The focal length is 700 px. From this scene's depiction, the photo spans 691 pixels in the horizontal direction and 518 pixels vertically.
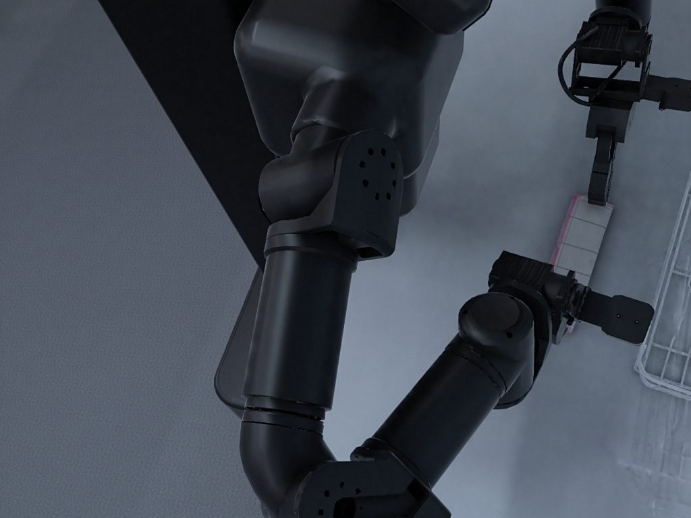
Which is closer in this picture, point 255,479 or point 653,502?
point 255,479

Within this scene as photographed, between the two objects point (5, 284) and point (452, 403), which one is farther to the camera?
point (5, 284)

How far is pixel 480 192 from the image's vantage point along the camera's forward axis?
1201 millimetres

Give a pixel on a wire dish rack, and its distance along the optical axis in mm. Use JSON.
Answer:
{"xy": [648, 376], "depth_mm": 908}

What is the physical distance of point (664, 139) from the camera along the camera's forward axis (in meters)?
1.186

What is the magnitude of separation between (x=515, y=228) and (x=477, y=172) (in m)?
0.130

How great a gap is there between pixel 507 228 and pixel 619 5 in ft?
1.215

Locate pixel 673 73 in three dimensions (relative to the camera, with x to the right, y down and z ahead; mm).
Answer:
(581, -328, 1248)

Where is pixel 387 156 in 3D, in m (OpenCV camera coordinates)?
(0.040, -0.097, 0.671)

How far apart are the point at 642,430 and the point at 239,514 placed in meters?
1.104

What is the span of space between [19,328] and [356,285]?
141.4cm

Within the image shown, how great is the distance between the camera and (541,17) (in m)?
1.369

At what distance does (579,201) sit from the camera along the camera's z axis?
1135mm

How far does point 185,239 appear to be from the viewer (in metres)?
2.184

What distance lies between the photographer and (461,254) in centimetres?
115.0

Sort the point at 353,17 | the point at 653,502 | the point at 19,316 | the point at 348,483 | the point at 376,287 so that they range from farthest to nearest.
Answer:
the point at 19,316 > the point at 376,287 > the point at 653,502 > the point at 353,17 > the point at 348,483

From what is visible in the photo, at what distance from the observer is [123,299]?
2117mm

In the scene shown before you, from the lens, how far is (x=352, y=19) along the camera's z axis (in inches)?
28.81
